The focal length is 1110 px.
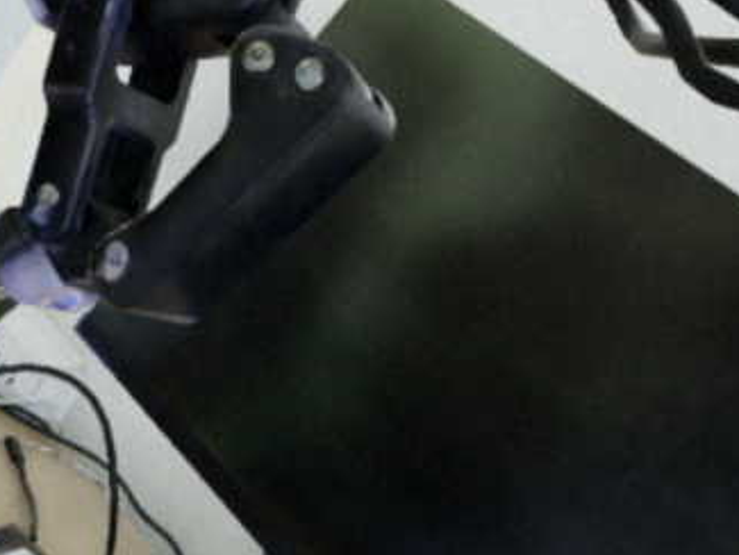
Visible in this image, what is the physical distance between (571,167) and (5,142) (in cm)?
69.9

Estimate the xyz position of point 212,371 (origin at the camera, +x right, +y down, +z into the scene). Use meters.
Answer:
(-0.114, 0.069, 0.803)

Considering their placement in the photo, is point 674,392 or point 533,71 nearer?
point 674,392

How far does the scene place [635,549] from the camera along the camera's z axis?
26.45 inches

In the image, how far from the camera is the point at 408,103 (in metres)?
0.80

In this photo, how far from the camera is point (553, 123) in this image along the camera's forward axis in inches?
29.98

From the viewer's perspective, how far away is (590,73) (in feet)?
3.14

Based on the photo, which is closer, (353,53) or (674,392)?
(674,392)

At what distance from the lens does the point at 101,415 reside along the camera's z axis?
728 millimetres

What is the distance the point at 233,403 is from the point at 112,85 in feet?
1.98

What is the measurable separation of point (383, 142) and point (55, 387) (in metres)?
0.84

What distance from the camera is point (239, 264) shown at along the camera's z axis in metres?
0.21

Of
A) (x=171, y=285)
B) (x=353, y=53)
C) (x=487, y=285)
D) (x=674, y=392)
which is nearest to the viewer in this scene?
(x=171, y=285)

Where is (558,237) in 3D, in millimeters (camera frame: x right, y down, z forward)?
(117, -24, 740)

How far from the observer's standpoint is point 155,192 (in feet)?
3.62

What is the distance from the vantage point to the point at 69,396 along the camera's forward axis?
1016 millimetres

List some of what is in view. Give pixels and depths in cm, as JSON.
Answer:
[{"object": "black cable", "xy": [112, 542], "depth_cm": 73.8}]

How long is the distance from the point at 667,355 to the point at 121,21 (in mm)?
550
